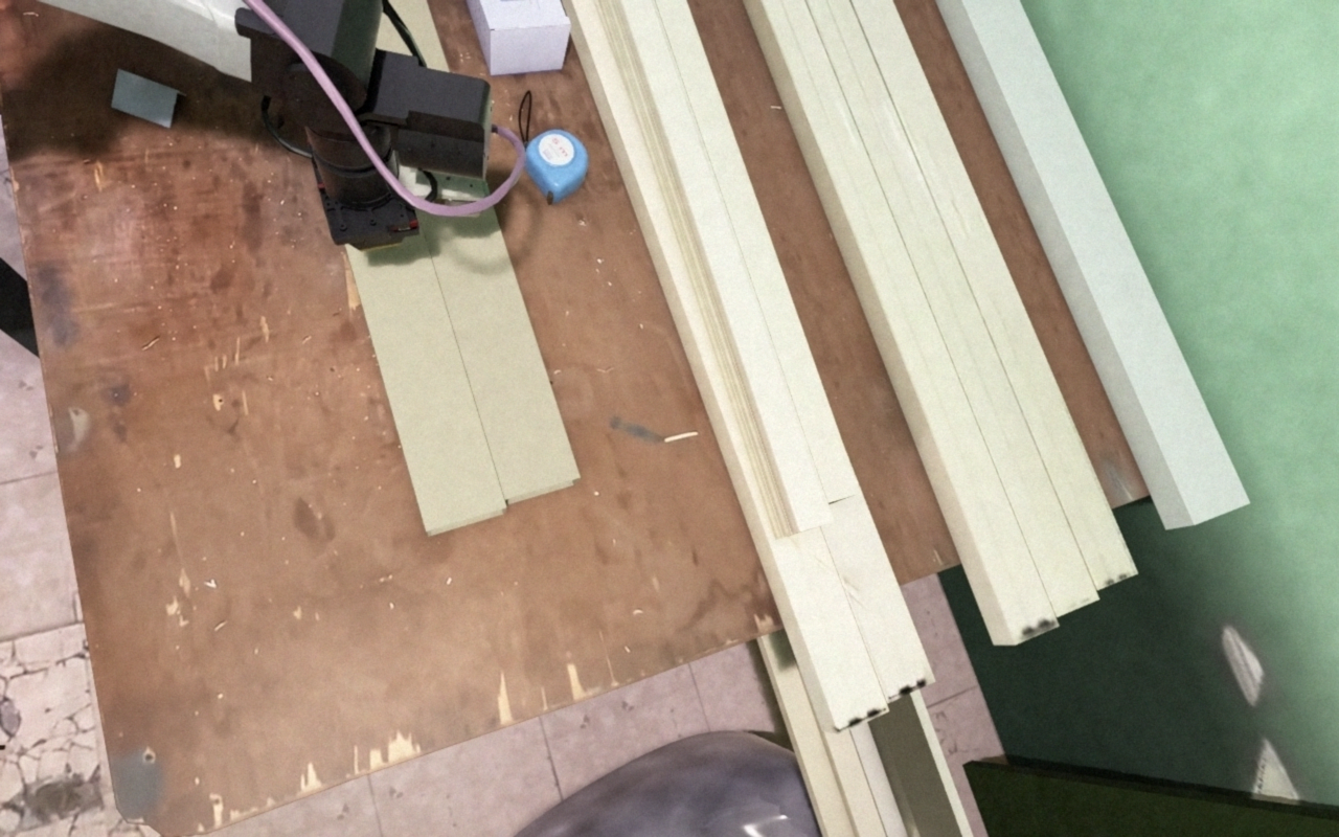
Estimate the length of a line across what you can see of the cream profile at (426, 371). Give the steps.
Physical size ≈ 7.6 cm
Edges: (384, 384), (462, 361)
Apparent size = √((462 - 384)² + (384 - 361)²) = 81 px
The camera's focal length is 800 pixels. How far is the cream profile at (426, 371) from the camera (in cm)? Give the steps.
Depth = focal length · physical size / apparent size = 800 · 7.6 / 81 = 75.1 cm
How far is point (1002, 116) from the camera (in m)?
1.087
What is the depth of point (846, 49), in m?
1.028
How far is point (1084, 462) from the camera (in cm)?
94.9
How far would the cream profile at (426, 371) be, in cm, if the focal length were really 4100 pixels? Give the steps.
Depth = focal length · physical size / apparent size = 4100 · 7.6 / 81 = 384.7 cm
